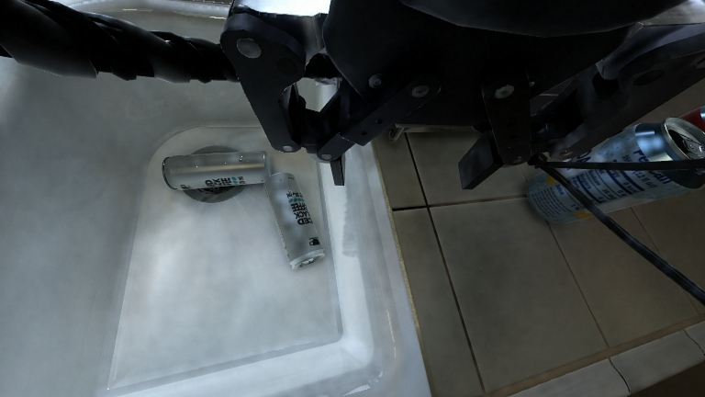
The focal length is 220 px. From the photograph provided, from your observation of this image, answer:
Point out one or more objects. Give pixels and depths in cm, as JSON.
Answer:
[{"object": "silver can", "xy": [301, 253], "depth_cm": 33.5}]

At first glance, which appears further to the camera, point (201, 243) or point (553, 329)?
point (201, 243)

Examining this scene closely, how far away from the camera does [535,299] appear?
232mm

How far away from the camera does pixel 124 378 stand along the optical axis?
11.22 inches

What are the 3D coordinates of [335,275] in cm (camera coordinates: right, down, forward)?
(-2.8, 12.8, 37.3)

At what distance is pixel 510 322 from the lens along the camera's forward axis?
21.7 cm

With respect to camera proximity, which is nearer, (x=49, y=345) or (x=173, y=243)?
(x=49, y=345)

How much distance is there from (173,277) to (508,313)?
1.452 ft

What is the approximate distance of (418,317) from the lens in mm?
201

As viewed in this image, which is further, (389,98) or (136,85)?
(136,85)

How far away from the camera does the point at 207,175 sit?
14.36 inches

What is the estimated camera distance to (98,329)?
280 mm

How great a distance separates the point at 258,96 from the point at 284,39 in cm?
2.2

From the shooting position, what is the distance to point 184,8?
28.8cm

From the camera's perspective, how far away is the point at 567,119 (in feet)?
0.349

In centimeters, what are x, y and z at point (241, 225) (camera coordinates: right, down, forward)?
(-19.4, 4.7, 39.2)

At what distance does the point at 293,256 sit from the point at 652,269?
467 mm

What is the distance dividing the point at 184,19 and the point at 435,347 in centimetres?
47.4
